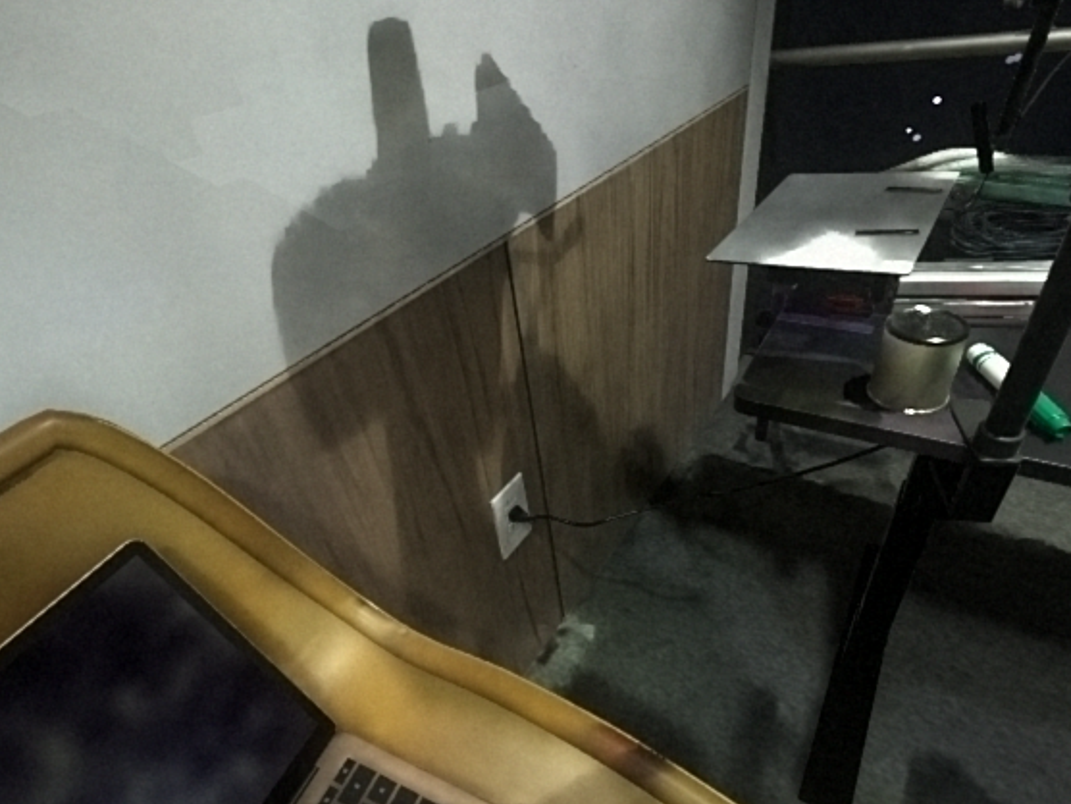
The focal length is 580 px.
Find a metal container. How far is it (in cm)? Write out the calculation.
Location: (914, 357)
Edge pixels: (900, 412), (933, 308)
Apparent span = √((933 - 900)² + (412 - 308)²) = 109 px
Real span ≈ 8.8 cm
Distance from the camera = focal length · real span / apparent span = 580 · 8.8 / 109 = 46.8 cm
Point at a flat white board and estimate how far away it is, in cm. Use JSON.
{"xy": [848, 240], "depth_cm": 63.2}
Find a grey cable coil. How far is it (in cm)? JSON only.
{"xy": [1048, 245], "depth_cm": 60.8}
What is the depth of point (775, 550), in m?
1.395
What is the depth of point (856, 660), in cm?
104.0
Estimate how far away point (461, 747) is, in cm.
41.3
